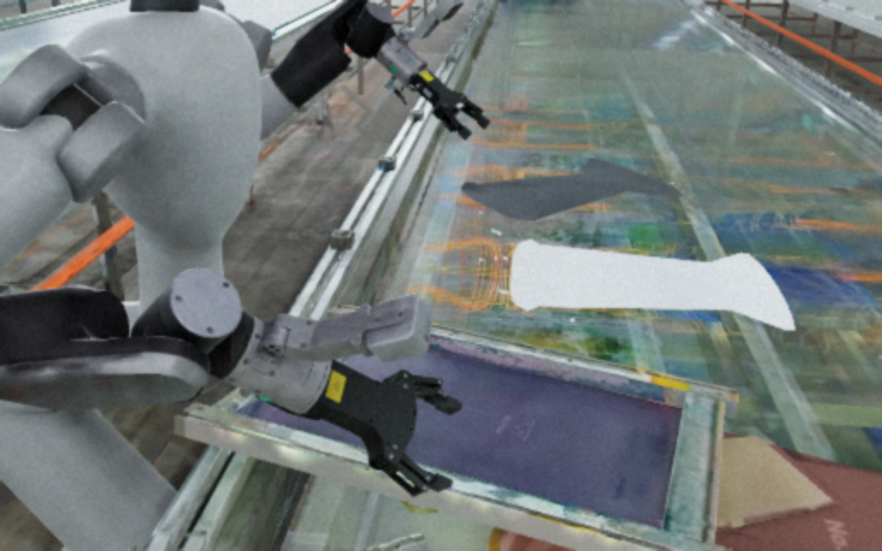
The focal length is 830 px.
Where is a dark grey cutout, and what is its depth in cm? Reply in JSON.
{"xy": [519, 198], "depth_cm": 186.1}
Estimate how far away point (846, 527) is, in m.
0.894
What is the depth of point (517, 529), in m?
0.789
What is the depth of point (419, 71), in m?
1.464
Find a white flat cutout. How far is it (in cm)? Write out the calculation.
Pixel: (534, 284)
Endpoints: (512, 273), (781, 292)
Apparent size = √((781 − 512)² + (292 − 273)²) = 270 px
Physical size ≈ 46.8 cm
Depth = focal length × physical size ÷ apparent size = 830 × 46.8 ÷ 270 = 143.9 cm
